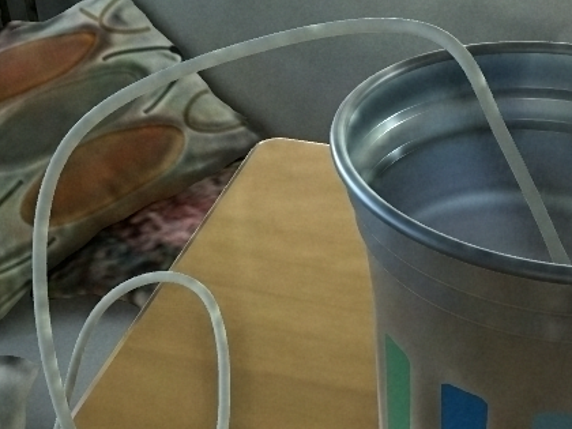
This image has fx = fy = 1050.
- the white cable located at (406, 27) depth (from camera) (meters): 0.248
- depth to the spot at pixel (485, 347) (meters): 0.202
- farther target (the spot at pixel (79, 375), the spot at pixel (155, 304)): spot at pixel (79, 375)
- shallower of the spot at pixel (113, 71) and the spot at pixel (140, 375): spot at pixel (140, 375)
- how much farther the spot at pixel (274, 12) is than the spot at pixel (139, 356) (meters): 0.975
